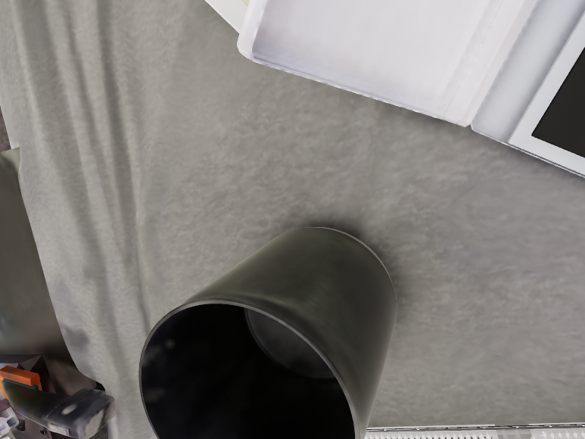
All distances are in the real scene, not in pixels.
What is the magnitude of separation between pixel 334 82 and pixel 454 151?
88 millimetres

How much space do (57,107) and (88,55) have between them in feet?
0.124

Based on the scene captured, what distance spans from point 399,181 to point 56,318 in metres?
0.276

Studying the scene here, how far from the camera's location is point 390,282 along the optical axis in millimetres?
202

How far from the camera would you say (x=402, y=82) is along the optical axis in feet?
0.512

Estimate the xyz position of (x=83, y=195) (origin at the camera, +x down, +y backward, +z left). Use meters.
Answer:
(-0.015, -0.273, 0.134)

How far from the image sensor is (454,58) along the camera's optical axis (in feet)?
0.556

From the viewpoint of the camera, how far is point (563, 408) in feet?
0.684

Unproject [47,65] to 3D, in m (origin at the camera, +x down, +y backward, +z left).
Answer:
(-0.094, -0.259, 0.149)

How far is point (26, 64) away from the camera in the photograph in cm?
26.4

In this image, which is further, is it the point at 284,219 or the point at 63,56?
the point at 63,56

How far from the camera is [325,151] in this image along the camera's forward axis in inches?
8.63

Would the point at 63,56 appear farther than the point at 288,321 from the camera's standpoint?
Yes

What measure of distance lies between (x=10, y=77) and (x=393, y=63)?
0.261 metres

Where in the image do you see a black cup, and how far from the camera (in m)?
[257,337], 0.221 m

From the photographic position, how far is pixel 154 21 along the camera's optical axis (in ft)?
0.768

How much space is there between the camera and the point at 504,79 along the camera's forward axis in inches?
7.18

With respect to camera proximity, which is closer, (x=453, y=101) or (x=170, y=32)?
(x=453, y=101)
